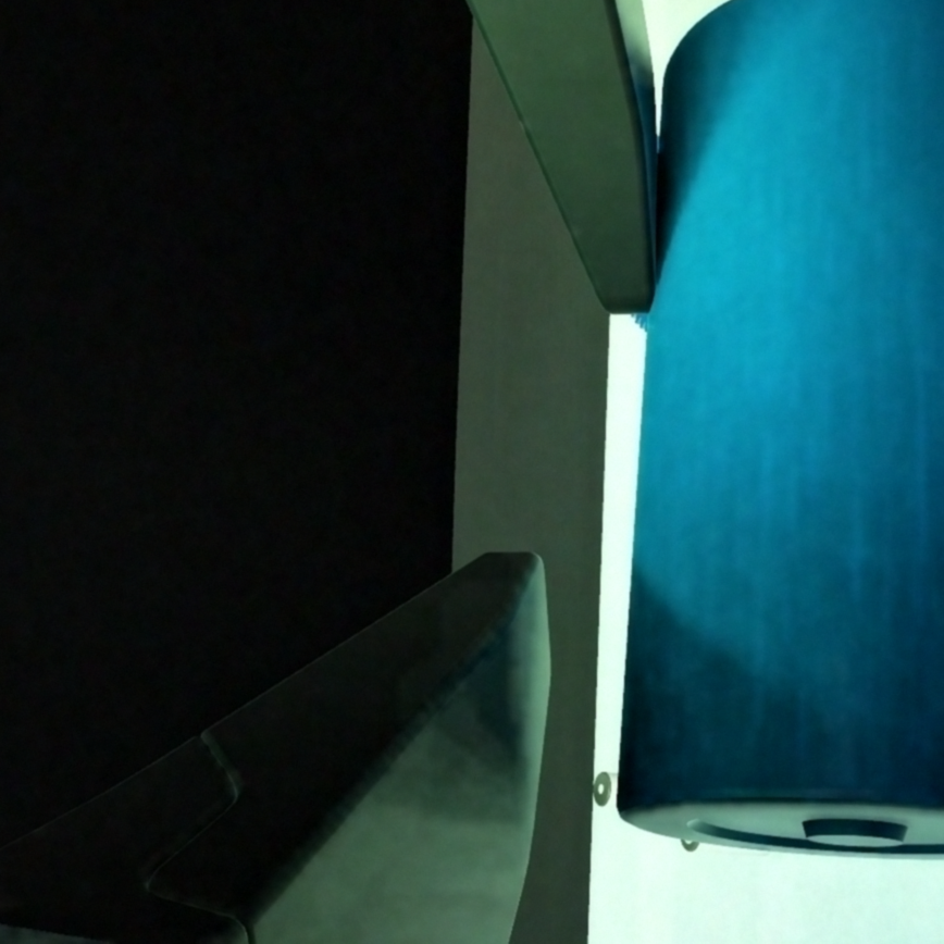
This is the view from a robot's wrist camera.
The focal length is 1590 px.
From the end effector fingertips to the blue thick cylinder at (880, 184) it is 31 millimetres.
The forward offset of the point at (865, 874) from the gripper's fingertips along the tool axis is 151 millimetres.
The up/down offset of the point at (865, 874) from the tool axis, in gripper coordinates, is 141 millimetres down.
